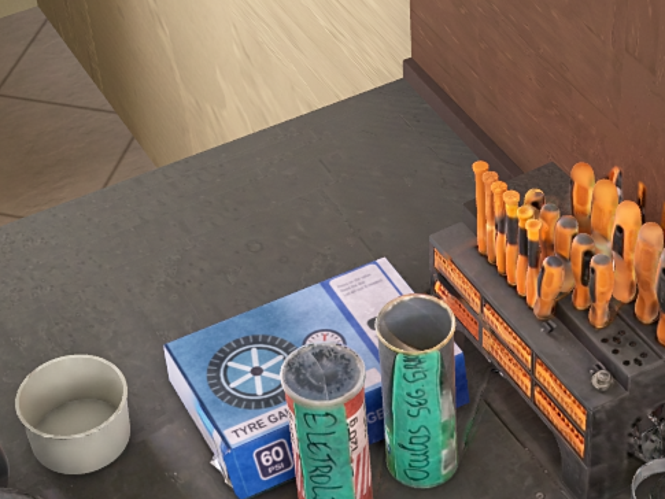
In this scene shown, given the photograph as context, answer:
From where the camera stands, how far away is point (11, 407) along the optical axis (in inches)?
64.13

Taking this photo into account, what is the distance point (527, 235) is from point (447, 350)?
127 millimetres

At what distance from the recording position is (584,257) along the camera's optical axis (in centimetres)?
142.2

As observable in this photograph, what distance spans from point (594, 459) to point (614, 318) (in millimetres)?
123

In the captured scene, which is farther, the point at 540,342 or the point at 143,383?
the point at 143,383

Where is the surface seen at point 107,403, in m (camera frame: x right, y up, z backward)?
(-0.217, -0.149, -1.622)

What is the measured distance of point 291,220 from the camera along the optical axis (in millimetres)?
1802

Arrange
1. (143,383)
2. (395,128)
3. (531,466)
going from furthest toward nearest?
(395,128) > (143,383) > (531,466)

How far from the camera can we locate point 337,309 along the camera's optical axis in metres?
1.631

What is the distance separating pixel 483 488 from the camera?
60.07 inches

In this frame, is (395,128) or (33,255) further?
(395,128)

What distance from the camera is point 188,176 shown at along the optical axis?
1865 mm

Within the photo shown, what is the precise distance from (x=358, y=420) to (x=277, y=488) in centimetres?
16.8

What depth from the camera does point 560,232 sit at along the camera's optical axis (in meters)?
1.435

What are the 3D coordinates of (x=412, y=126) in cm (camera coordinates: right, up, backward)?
(9.0, 13.8, -190.5)

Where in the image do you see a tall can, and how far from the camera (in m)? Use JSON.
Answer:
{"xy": [339, 476], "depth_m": 1.436}

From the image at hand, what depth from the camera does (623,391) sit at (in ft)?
4.683

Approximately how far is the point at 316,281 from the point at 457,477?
0.959ft
